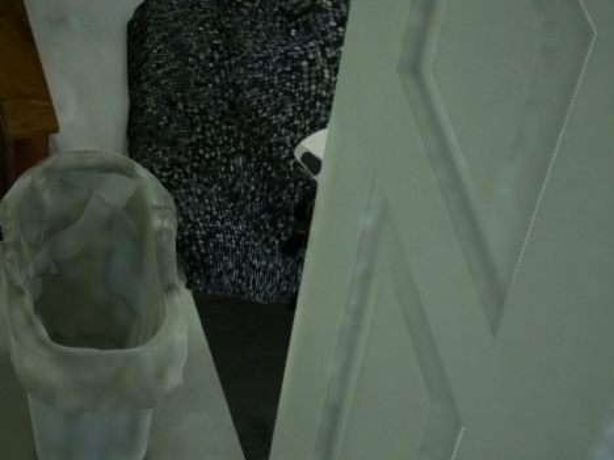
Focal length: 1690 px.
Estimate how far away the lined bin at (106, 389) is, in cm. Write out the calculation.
True span ≈ 18.1 cm
Edges: (6, 315), (180, 298)
Span in pixels = √((180 - 6)² + (315 - 298)²) = 175 px
Depth = focal length × true span / span in pixels = 1690 × 18.1 / 175 = 174.8 cm
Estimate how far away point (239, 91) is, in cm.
230.3
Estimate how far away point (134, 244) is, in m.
1.977
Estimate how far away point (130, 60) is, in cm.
232.6
